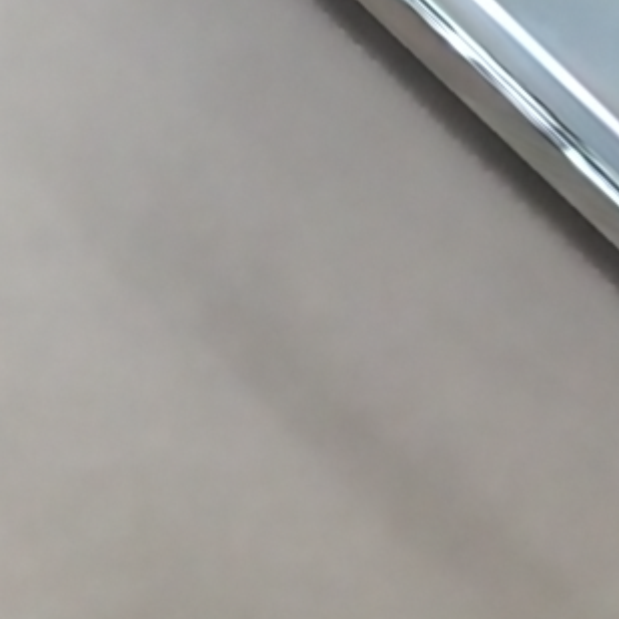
(1) Distance of the surface at (589, 445) from the lens in millimetres? Leave out the unit.
Solution: 340
(2) What's the depth of the surface at (335, 391) in this frame in millimetres? Leave out the unit.
Solution: 328
(3) Does the surface at (453, 479) lie beyond 250 mm of the camera? (yes/no)
Solution: yes
(4) Compute the norm of the vector from the surface at (435, 433) to the surface at (453, 479). (Unit: millimetres) Leave out the unit.
Solution: 9
(5) Can you tell if the surface at (435, 433) is more than 200 mm away from the camera? (yes/no)
Solution: yes
